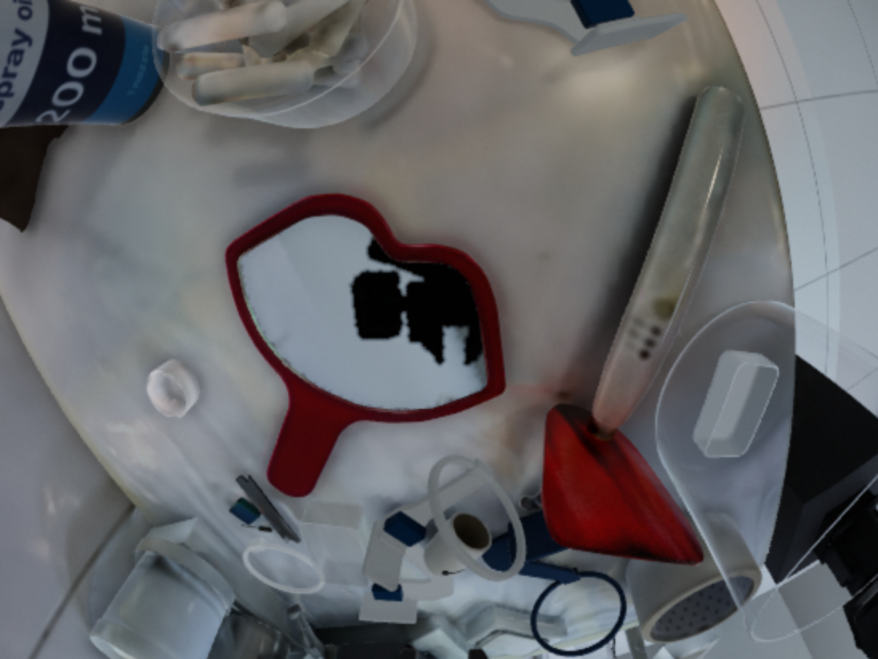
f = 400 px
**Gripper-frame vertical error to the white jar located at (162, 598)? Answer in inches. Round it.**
3 inches down

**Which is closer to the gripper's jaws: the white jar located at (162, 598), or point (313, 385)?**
Point (313, 385)

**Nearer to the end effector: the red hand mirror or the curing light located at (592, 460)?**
The curing light

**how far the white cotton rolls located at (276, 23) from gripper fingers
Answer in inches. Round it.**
7 inches

